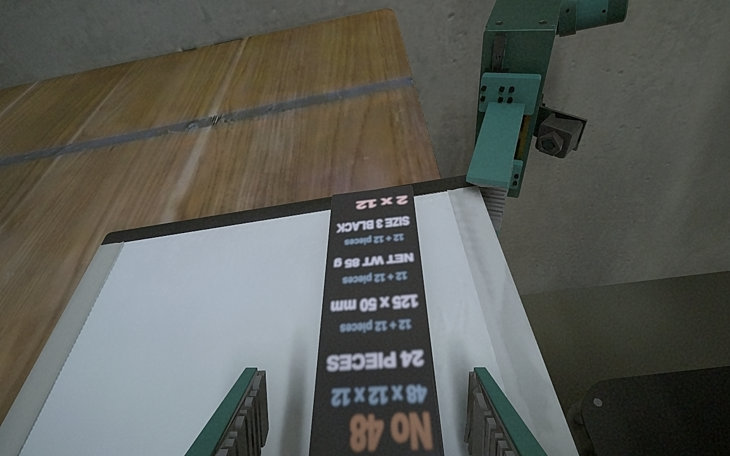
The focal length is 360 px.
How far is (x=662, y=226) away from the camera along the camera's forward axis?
886mm

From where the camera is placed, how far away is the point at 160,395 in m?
0.184

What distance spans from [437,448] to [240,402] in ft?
0.209

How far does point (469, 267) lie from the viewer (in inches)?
7.88

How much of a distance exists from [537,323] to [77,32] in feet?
3.946

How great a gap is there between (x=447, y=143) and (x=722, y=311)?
0.964m

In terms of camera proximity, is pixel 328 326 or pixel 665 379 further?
pixel 665 379

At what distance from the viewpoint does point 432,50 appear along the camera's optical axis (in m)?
0.548

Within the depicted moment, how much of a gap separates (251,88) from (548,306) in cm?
103.1

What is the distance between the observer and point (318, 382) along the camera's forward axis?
0.135 metres

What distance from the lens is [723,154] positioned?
72.2 centimetres

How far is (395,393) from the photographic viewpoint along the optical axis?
0.128m

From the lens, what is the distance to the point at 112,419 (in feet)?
0.593

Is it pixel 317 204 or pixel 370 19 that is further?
pixel 370 19

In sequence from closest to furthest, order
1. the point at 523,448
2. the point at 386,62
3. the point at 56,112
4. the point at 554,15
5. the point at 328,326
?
1. the point at 523,448
2. the point at 328,326
3. the point at 554,15
4. the point at 386,62
5. the point at 56,112

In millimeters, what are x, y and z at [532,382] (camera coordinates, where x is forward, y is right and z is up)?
(158, 74, -68)

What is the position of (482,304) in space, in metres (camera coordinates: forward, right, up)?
(0.185, 0.061, -0.040)
